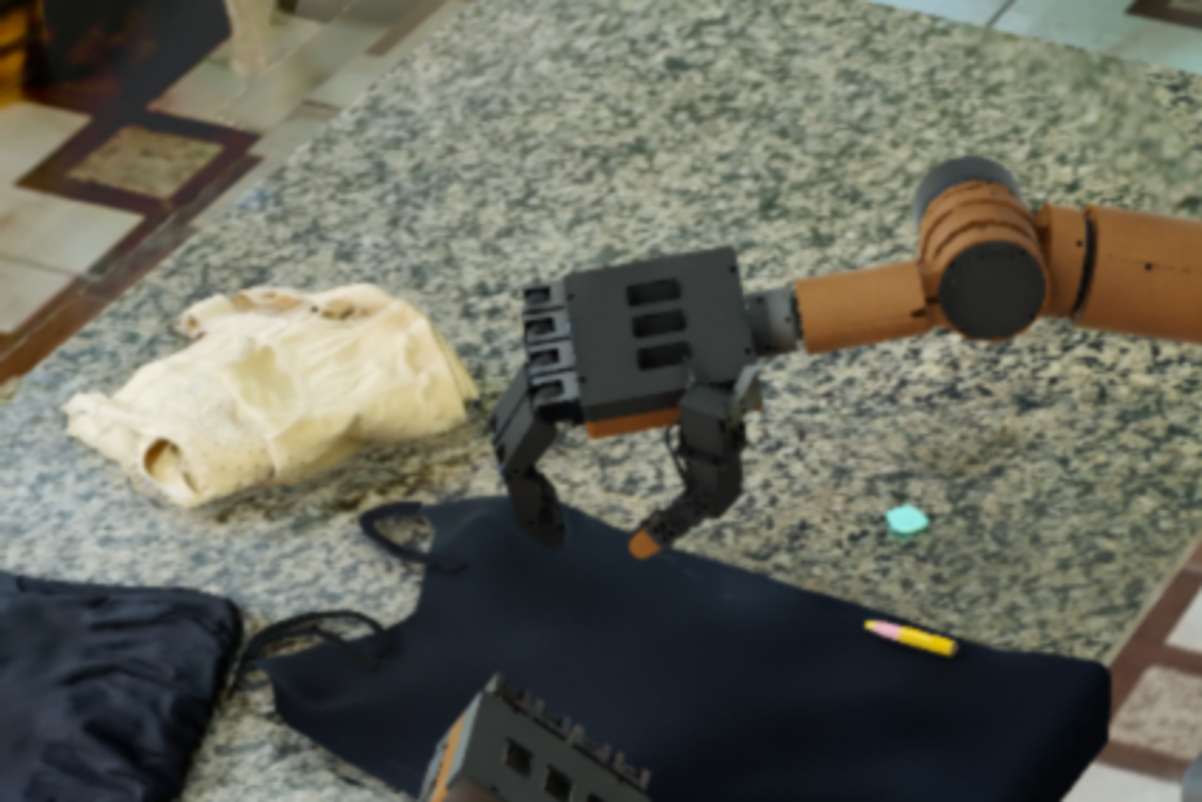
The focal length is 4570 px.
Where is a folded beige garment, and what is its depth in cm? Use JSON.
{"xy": [316, 378], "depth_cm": 335.1}
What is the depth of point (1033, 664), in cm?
313.4
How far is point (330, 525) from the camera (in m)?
3.257
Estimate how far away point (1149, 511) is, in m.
3.306
